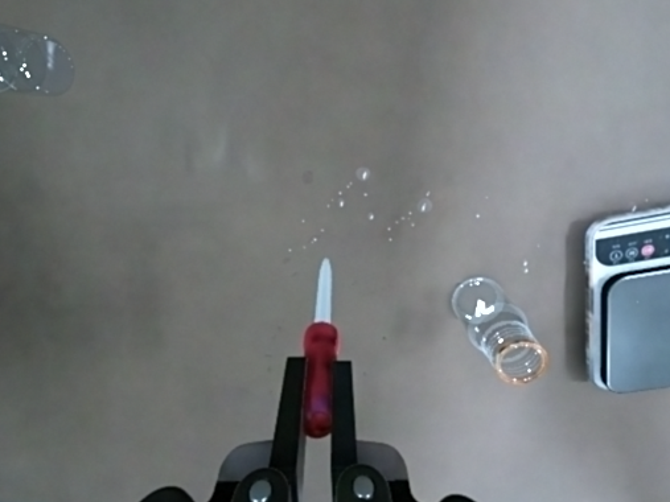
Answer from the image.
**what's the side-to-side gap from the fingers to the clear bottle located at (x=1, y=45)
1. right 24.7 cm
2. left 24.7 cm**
2

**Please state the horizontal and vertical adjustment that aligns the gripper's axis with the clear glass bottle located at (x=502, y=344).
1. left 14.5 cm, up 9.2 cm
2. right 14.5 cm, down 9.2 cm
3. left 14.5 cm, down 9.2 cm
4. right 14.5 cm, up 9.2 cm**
2

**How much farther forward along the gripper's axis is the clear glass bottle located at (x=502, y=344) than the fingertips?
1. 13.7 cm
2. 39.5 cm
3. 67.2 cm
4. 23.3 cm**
1

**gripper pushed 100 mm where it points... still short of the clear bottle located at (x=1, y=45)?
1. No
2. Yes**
2

